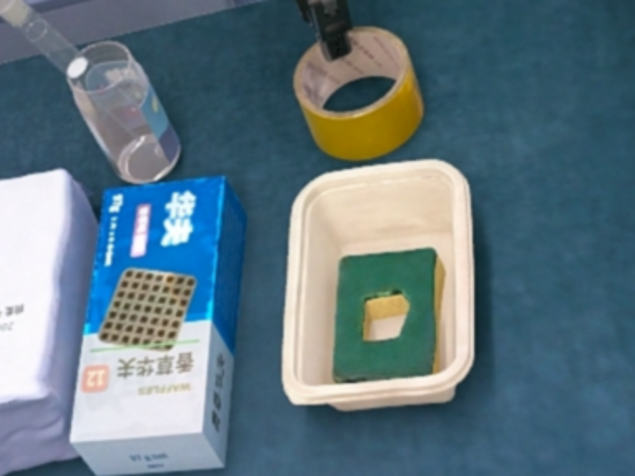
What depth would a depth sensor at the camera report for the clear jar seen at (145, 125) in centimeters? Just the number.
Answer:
124.0
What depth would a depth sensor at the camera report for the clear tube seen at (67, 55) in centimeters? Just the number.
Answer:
119.2
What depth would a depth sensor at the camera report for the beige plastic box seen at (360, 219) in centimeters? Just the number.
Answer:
118.6
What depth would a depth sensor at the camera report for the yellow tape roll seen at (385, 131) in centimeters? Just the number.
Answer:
122.9
